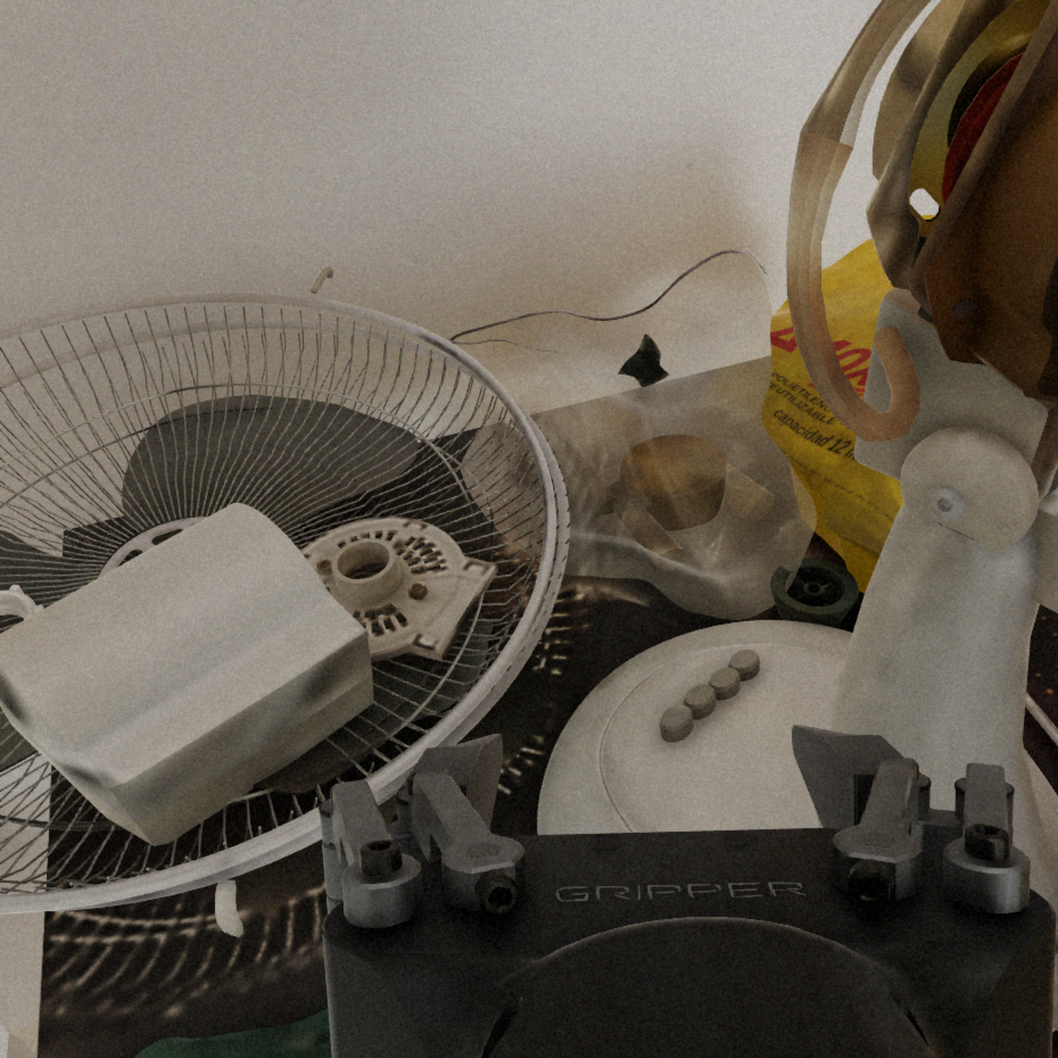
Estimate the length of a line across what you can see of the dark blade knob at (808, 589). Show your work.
Actual size: about 4.8 cm
Opposite edges: (770, 584), (857, 597)
Apparent size = sqrt((857 - 770)^2 + (597 - 584)^2) = 88 px
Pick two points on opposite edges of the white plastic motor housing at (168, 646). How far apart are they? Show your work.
Actual size: about 10.9 cm
Opposite edges: (116, 568), (258, 781)
Apparent size = sqrt((258 - 116)^2 + (781 - 568)^2) = 256 px
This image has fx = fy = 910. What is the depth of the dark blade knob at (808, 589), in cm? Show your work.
Distance from the camera = focal length * actual size / apparent size = 910 * 4.8 / 88 = 49.6 cm
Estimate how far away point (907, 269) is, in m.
0.220
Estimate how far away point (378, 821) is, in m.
0.132
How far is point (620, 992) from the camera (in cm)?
7.9
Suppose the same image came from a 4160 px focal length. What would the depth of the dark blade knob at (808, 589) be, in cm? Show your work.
Distance from the camera = focal length * actual size / apparent size = 4160 * 4.8 / 88 = 226.9 cm
